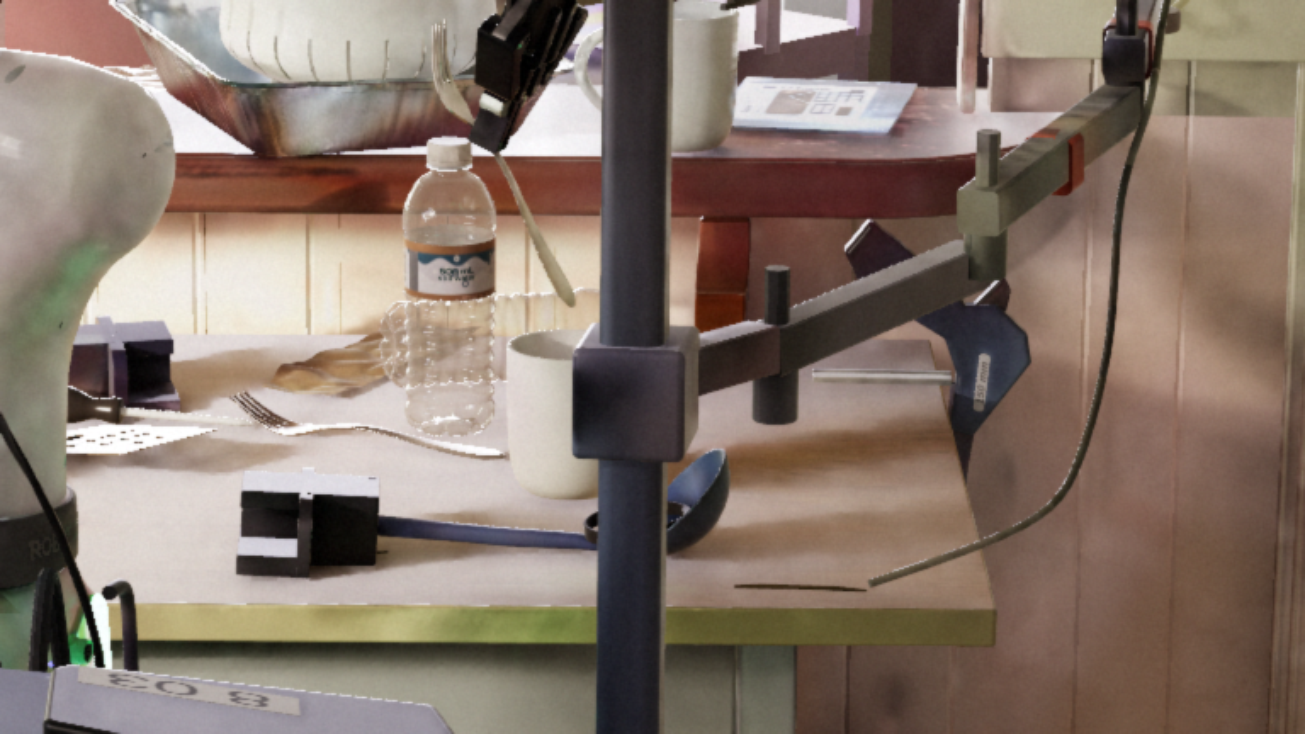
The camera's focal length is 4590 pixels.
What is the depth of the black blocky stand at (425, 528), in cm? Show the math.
Real size ≈ 21.2 cm
Edge pixels: (241, 519), (586, 537)
Apparent size = √((586 − 241)² + (537 − 519)²) = 345 px
Distance = focal length × real size ÷ apparent size = 4590 × 21.2 ÷ 345 = 282.1 cm
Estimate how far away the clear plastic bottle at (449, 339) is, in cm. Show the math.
Real size ≈ 18.2 cm
Edge pixels: (449, 166), (449, 436)
Apparent size = 436 − 166 = 270 px
Distance = focal length × real size ÷ apparent size = 4590 × 18.2 ÷ 270 = 309.4 cm
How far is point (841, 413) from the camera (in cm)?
315.8
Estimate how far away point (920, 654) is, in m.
3.48
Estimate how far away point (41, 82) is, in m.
2.39
